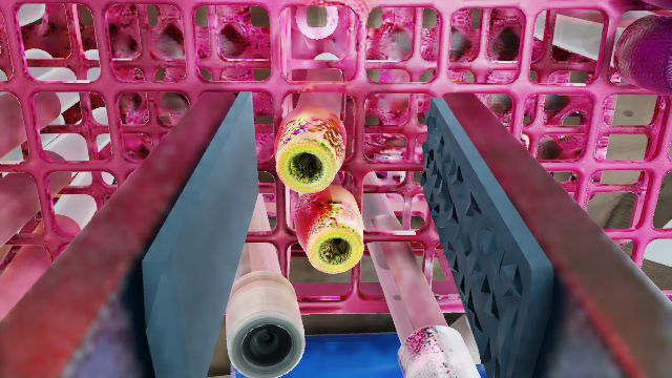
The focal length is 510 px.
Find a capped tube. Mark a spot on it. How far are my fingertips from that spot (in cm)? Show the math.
Where the fingertips would meet: at (338, 143), depth: about 9.5 cm
Capped tube: at (253, 335), depth: about 10.1 cm
Forward = object depth - fingertip depth = 10.1 - 9.5 = 0.6 cm
Right of the fingertips: about -1.7 cm
Down from the fingertips: about 3.7 cm
Distance = sqrt(forward^2 + right^2 + down^2) = sqrt(0.6^2 + (-1.7)^2 + 3.7^2) = 4.1 cm
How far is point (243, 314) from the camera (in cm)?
10.0
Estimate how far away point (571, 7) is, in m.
0.120
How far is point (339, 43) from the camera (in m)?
0.183
